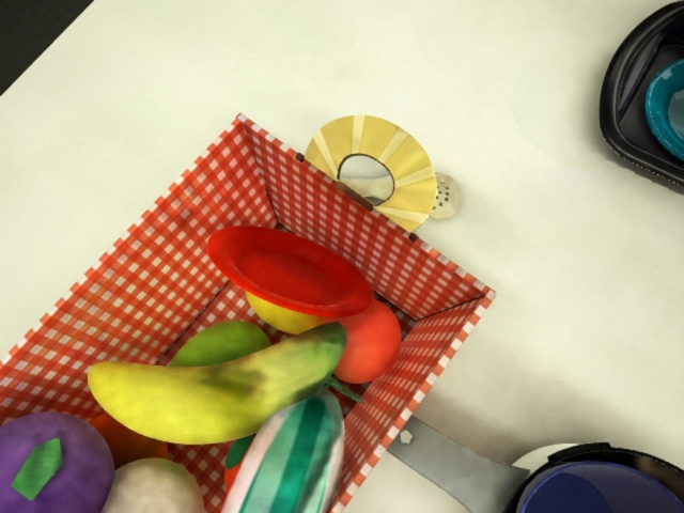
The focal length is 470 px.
Q1. Measure how far the surface at (87, 387) and the yellow toy @ (122, 389) are from each other. Give it in centimeters. Roughly is fine.
A1. 7 cm

Q2. Measure how far the surface at (114, 200) and the red toy @ (328, 282) are from each other. Give it in centimeters. Roughly is fine.
A2. 20 cm

Q3. Measure how far the surface at (371, 215) and the surface at (554, 157) are from each other. Give it in centimeters. Roughly is fine.
A3. 19 cm

Q4. Measure how far the surface at (432, 14) and the surface at (197, 466) are from each other. Give it in centimeters. Roughly is fine.
A4. 40 cm

Q5. Tell me how much more distant the red toy @ (328, 282) is than the yellow toy @ (122, 389). Give it in centimeters. Roughly is fine.
A5. 6 cm

Q6. please estimate depth for the surface at (87, 387)
Give it in centimeters. Roughly is fine.
A6. 30 cm

Q7. At what distance from the camera does the surface at (371, 215) appear? Give it in centimeters. Roughly is fine.
A7. 26 cm

